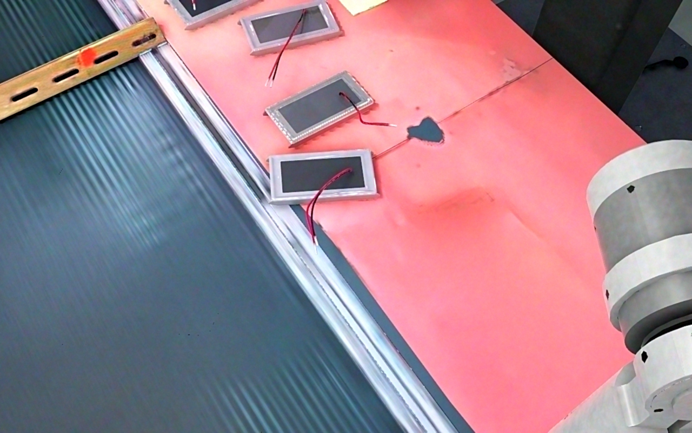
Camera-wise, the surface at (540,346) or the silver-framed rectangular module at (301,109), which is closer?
the surface at (540,346)
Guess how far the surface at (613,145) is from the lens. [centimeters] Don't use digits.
eighty-one centimetres
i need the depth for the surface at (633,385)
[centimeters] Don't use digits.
twenty-nine centimetres
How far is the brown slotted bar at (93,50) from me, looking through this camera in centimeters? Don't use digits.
eighty-three centimetres
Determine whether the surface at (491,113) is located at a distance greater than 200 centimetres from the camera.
no
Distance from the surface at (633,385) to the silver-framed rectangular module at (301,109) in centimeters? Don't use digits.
fifty-seven centimetres
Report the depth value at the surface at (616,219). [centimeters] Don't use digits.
thirty centimetres
